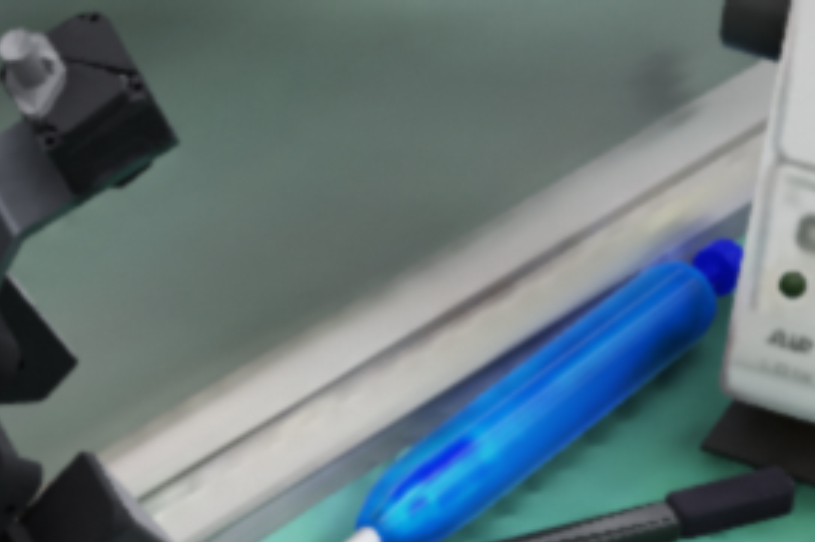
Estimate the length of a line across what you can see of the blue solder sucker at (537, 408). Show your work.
Actual size ≈ 2.7 cm
Edge pixels: (509, 371), (566, 446)
Size in the image = √((566 − 509)² + (446 − 371)²) = 94 px
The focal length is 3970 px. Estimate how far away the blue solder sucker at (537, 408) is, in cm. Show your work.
Distance = focal length × actual size / size in the image = 3970 × 2.7 / 94 = 114.0 cm
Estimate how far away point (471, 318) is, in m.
1.190
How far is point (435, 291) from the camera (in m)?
1.192
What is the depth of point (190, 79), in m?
1.331
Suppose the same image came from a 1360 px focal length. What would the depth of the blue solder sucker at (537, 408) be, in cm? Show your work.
Distance = focal length × actual size / size in the image = 1360 × 2.7 / 94 = 39.1 cm
